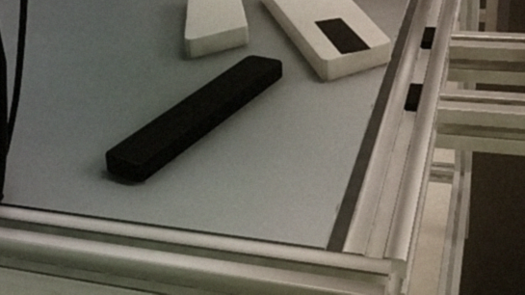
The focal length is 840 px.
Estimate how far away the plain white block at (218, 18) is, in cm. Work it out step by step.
Actual size ~ 4.6 cm
Endpoints: (185, 22), (245, 16)
Size in the image = sqrt((245 - 185)**2 + (22 - 16)**2) = 60 px
Depth = focal length * actual size / size in the image = 840 * 4.6 / 60 = 64.4 cm
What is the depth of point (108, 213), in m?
0.45
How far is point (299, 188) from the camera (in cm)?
45.4
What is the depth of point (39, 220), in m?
0.45
